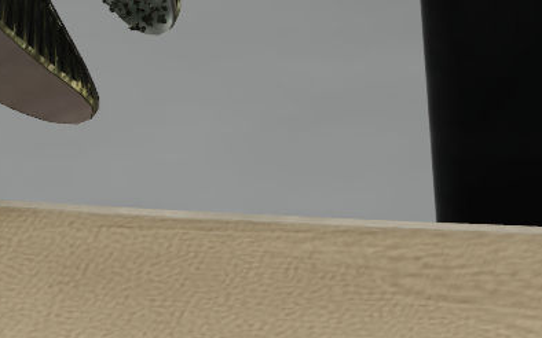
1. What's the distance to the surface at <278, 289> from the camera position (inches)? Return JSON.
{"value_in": 22.4}
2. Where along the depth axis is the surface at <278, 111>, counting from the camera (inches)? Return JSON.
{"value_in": 93.1}
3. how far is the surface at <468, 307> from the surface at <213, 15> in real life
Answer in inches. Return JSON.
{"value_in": 78.3}
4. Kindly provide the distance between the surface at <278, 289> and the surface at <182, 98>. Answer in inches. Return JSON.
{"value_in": 72.3}
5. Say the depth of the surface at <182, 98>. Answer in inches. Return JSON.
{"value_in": 94.6}
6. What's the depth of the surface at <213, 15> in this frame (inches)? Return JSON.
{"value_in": 99.9}
